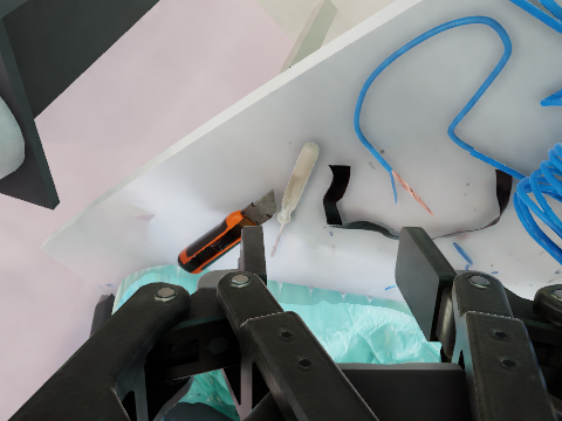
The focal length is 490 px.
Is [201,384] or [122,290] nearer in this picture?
[201,384]

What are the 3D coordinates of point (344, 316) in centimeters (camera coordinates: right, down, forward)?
(5.7, 9.5, 44.0)

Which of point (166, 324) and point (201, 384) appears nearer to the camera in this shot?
point (166, 324)

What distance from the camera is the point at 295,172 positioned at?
0.36m

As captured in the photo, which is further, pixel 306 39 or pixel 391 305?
pixel 306 39

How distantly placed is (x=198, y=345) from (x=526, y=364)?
7.0 cm

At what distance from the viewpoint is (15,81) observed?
0.38 metres

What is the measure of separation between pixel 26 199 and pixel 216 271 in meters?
0.42

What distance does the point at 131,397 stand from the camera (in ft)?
0.32

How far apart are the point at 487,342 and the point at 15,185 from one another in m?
0.48

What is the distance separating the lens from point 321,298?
45.5 cm

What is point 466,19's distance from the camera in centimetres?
26.1

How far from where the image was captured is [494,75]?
277 mm

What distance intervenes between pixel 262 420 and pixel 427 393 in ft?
0.10

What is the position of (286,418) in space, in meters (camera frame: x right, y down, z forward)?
(0.001, 0.034, 0.080)

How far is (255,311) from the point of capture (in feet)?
0.36

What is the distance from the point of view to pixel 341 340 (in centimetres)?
43.2
